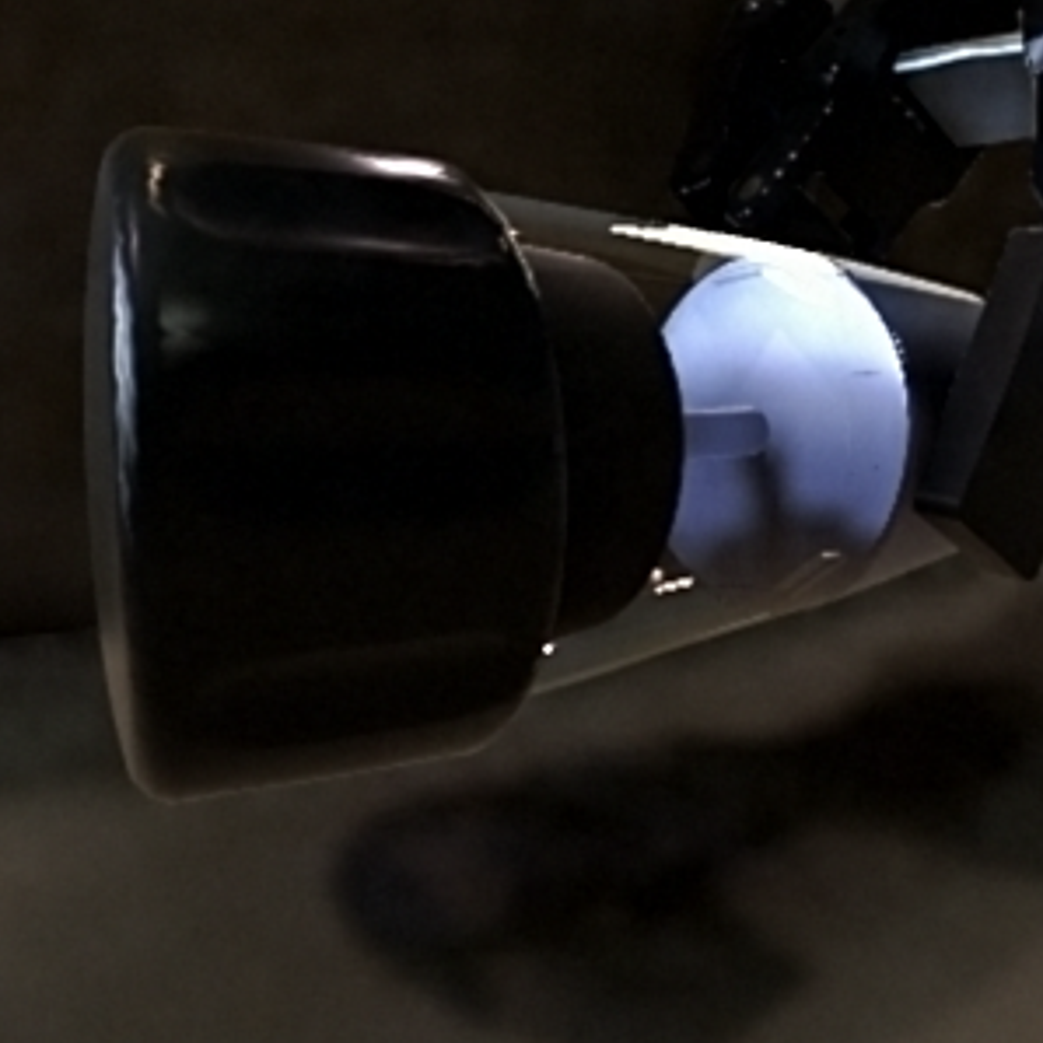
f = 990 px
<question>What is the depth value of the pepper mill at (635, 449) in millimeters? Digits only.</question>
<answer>78</answer>
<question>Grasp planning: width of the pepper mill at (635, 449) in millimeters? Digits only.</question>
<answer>46</answer>
